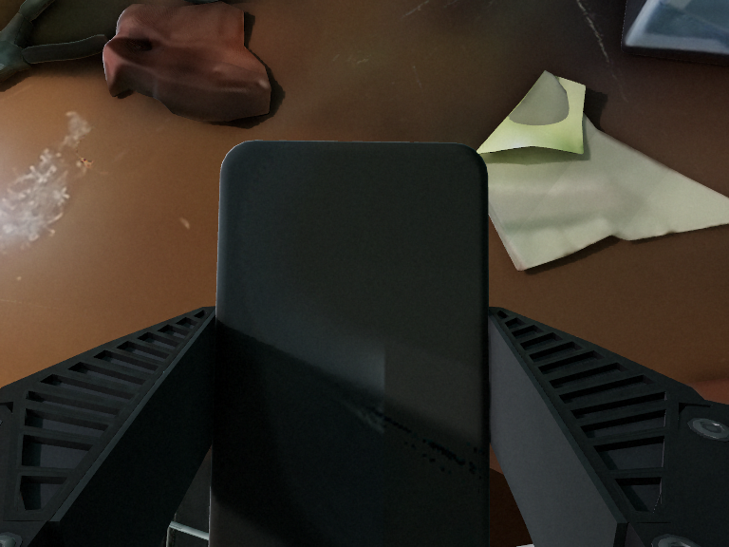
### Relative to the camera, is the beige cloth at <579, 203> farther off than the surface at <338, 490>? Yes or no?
Yes

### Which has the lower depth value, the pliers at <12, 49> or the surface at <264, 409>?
The surface at <264, 409>

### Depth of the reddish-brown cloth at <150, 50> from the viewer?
28.8 cm

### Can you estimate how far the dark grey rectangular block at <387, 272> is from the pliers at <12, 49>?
30.6 cm

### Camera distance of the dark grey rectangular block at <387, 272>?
11.0 cm

